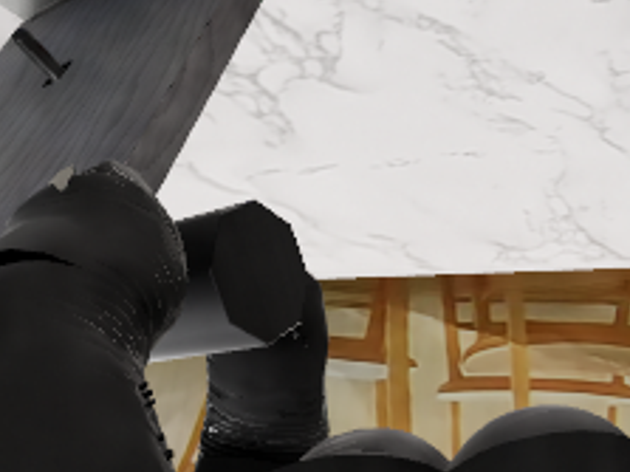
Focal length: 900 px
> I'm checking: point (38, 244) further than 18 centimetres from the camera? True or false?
False
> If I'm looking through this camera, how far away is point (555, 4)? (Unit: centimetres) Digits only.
31.1
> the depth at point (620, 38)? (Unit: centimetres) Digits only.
32.4
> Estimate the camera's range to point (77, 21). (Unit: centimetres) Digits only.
22.4
